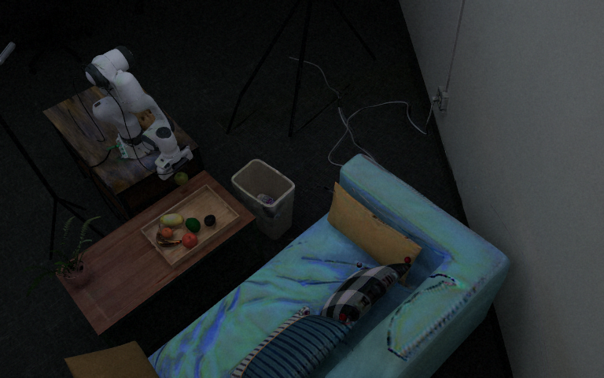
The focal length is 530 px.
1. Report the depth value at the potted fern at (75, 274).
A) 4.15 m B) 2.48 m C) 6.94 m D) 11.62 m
B) 2.48 m
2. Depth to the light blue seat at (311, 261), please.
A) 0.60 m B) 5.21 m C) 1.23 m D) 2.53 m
D) 2.53 m
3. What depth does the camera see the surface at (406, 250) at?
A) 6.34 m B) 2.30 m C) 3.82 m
B) 2.30 m
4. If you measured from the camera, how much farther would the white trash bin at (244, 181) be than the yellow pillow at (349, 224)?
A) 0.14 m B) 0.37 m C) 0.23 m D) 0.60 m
D) 0.60 m
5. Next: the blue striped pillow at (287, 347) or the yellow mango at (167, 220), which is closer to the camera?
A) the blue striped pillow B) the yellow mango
A) the blue striped pillow
